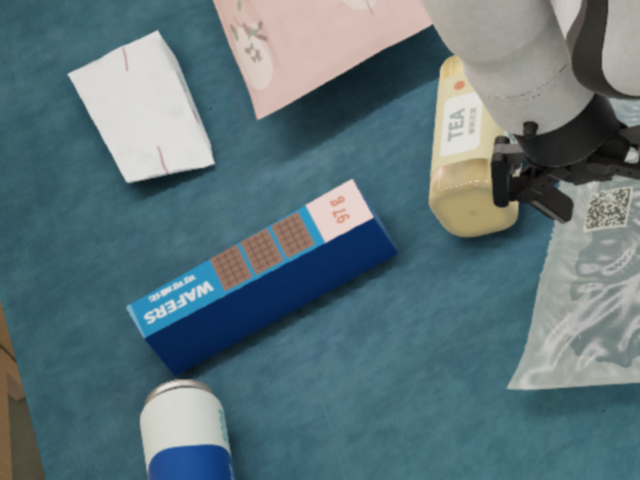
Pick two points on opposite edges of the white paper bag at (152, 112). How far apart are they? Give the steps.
Actual span ≈ 8.4 cm
Opposite edges: (103, 137), (190, 94)
Apparent span = √((190 − 103)² + (137 − 94)²) = 97 px
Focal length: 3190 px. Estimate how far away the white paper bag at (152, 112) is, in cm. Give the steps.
Depth = focal length × actual span ÷ apparent span = 3190 × 8.4 ÷ 97 = 276.2 cm
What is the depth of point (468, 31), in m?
2.25
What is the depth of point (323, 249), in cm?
255.5
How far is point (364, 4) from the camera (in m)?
2.68
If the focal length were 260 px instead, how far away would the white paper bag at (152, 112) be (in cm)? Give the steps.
Depth = focal length × actual span ÷ apparent span = 260 × 8.4 ÷ 97 = 22.5 cm
